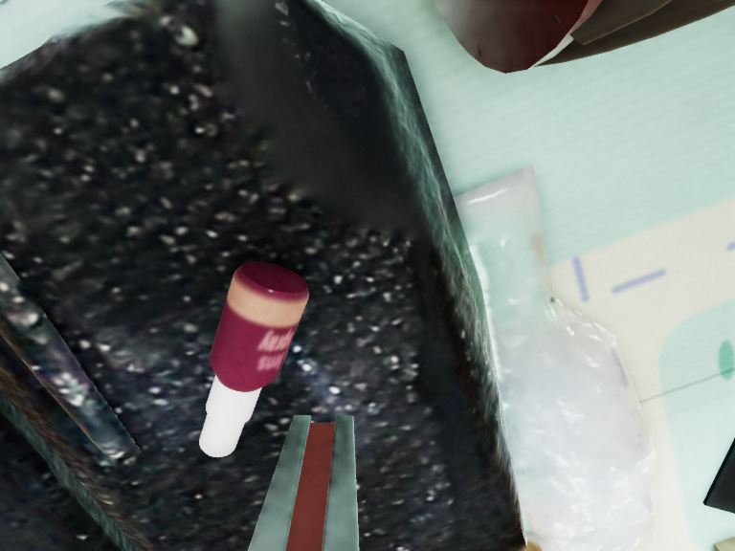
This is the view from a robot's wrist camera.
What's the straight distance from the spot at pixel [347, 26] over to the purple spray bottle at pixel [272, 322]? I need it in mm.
124 millimetres
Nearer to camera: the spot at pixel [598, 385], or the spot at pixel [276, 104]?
That's the spot at pixel [276, 104].
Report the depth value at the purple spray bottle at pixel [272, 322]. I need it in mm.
The camera is 168 millimetres from the purple spray bottle at pixel [272, 322].
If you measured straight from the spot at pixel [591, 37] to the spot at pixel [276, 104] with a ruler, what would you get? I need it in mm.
Approximately 115 millimetres.
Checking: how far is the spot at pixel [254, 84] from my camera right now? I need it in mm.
170 millimetres or so.
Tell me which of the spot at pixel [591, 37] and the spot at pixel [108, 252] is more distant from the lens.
The spot at pixel [108, 252], it's more distant.
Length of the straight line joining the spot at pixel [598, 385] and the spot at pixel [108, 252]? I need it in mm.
They're about 274 millimetres apart.
